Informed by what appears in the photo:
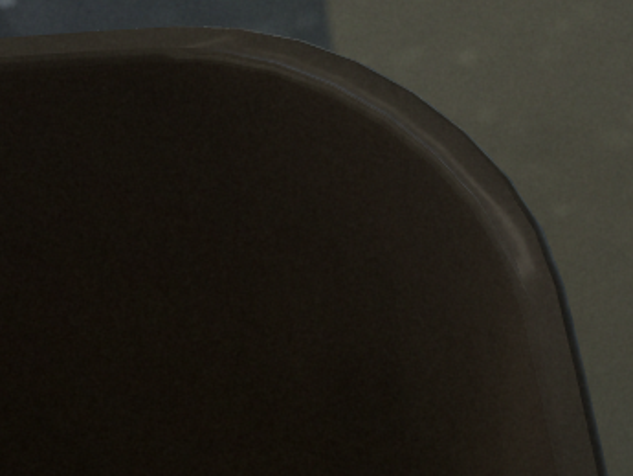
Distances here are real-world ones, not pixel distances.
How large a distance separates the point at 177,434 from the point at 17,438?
0.072 feet

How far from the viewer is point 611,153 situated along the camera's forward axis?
0.464m

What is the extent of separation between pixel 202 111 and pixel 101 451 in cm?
7.4

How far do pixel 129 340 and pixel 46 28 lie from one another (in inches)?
12.84

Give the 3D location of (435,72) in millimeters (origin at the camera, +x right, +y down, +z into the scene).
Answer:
(35, -48, 489)

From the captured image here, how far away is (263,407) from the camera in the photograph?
223 millimetres

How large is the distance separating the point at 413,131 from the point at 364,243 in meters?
0.025

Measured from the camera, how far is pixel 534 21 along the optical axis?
49.1 centimetres

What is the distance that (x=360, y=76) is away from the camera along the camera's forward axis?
0.165m

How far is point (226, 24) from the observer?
1.680ft

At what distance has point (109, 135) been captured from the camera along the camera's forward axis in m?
0.182

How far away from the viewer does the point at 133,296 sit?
0.674 ft

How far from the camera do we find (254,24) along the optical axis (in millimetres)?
510

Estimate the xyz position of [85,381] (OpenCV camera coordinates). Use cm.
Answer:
(-3.0, 1.9, 22.1)

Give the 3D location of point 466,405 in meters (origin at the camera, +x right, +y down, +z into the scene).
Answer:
(0.017, 0.019, 0.187)

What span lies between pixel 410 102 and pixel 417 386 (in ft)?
0.153

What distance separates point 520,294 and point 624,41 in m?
0.344

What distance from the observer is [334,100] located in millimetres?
166
